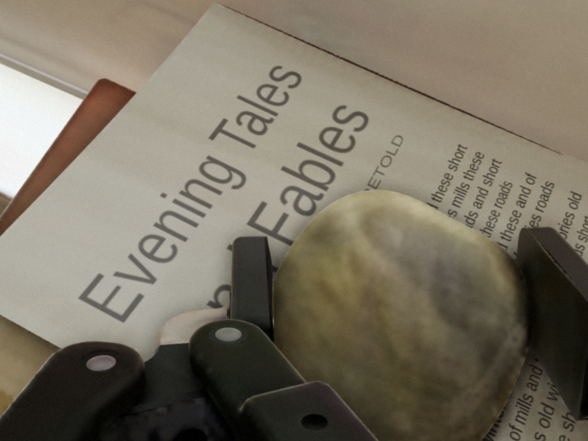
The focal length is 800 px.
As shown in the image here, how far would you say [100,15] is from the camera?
28.9 cm

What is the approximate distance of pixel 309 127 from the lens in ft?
0.657

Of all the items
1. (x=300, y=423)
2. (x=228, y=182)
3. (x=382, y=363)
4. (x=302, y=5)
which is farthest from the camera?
(x=302, y=5)

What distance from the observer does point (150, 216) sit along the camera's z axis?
177 mm

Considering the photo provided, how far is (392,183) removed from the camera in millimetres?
194

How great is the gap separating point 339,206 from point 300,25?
0.097 meters

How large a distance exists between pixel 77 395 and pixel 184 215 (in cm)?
7.7

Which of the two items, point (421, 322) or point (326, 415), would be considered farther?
point (421, 322)

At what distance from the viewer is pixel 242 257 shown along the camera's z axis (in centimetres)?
15.1

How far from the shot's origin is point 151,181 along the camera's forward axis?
0.183 meters

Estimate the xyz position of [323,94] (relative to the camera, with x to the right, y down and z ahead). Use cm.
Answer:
(0.8, -3.2, 20.7)

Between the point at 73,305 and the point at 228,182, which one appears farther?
the point at 228,182

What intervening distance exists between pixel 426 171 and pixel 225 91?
0.054 metres

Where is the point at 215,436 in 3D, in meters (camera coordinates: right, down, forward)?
(-0.012, 0.032, 0.118)

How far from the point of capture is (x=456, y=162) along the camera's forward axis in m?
0.200

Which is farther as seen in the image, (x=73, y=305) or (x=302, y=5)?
(x=302, y=5)

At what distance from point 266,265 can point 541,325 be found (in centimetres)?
5.4

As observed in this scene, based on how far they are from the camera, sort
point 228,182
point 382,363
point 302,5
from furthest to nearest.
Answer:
point 302,5, point 228,182, point 382,363

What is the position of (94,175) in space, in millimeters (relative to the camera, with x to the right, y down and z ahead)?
(-45, -10, 181)

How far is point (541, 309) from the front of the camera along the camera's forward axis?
154 millimetres

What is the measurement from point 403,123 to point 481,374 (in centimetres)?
7.6

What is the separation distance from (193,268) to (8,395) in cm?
4.9

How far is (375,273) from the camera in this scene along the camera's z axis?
15.7 centimetres
